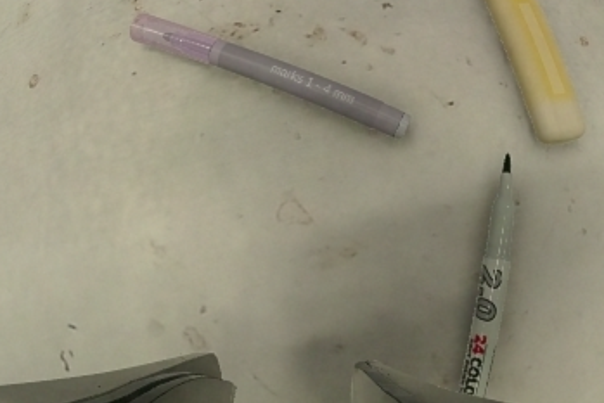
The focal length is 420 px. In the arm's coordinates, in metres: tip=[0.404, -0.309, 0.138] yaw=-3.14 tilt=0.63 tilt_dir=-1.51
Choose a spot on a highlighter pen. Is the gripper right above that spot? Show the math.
Highlighter pen: pixel (559, 128)
Going straight down, the gripper lands at: (303, 321)
Offset right in the image ≈ 0.096 m
Offset up in the image ≈ 0.069 m
Image right, in the arm's axes = (cos(yaw), sin(yaw)) = (cos(-3.14), sin(-3.14)) = (-1.000, -0.002)
Image up, in the arm's axes = (-sin(yaw), cos(yaw)) = (0.002, -1.000)
Move = offset right × image right + offset up × image up = 0.096 × (-1.000, -0.002) + 0.069 × (0.002, -1.000) = (-0.096, -0.069) m
Goal = tip + move = (0.404, -0.309) + (-0.096, -0.069) = (0.308, -0.378) m
Length of the move = √((-0.096)² + (-0.069)²) = 0.118 m
Lined up (within 0.02 m)? 0.118 ≥ 0.02, so no
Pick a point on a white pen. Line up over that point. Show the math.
White pen: pixel (492, 287)
Going straight down, the gripper lands at: (303, 321)
Offset right in the image ≈ 0.066 m
Offset up in the image ≈ 0.011 m
Image right, in the arm's axes = (cos(yaw), sin(yaw)) = (cos(-3.14), sin(-3.14)) = (-1.000, -0.002)
Image up, in the arm's axes = (-sin(yaw), cos(yaw)) = (0.002, -1.000)
Move = offset right × image right + offset up × image up = 0.066 × (-1.000, -0.002) + 0.011 × (0.002, -1.000) = (-0.066, -0.011) m
Goal = tip + move = (0.404, -0.309) + (-0.066, -0.011) = (0.338, -0.320) m
Length of the move = √((-0.066)² + (-0.011)²) = 0.067 m
Lined up already (within 0.02 m)? 0.067 ≥ 0.02, so no
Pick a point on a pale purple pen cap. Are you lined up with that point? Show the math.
Pale purple pen cap: pixel (194, 40)
Going straight down, the gripper lands at: (303, 321)
Offset right in the image ≈ -0.042 m
Offset up in the image ≈ 0.105 m
Image right, in the arm's axes = (cos(yaw), sin(yaw)) = (cos(-3.14), sin(-3.14)) = (-1.000, -0.002)
Image up, in the arm's axes = (-sin(yaw), cos(yaw)) = (0.002, -1.000)
Move = offset right × image right + offset up × image up = -0.042 × (-1.000, -0.002) + 0.105 × (0.002, -1.000) = (0.042, -0.105) m
Goal = tip + move = (0.404, -0.309) + (0.042, -0.105) = (0.446, -0.414) m
Length of the move = √(0.042² + (-0.105)²) = 0.113 m
Lined up (within 0.02 m)? 0.113 ≥ 0.02, so no
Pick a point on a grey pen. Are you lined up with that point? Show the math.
Grey pen: pixel (310, 90)
Going straight down, the gripper lands at: (303, 321)
Offset right in the image ≈ 0.003 m
Offset up in the image ≈ 0.082 m
Image right, in the arm's axes = (cos(yaw), sin(yaw)) = (cos(-3.14), sin(-3.14)) = (-1.000, -0.002)
Image up, in the arm's axes = (-sin(yaw), cos(yaw)) = (0.002, -1.000)
Move = offset right × image right + offset up × image up = 0.003 × (-1.000, -0.002) + 0.082 × (0.002, -1.000) = (-0.003, -0.082) m
Goal = tip + move = (0.404, -0.309) + (-0.003, -0.082) = (0.401, -0.391) m
Length of the move = √((-0.003)² + (-0.082)²) = 0.082 m
Lined up (within 0.02 m)? 0.082 ≥ 0.02, so no
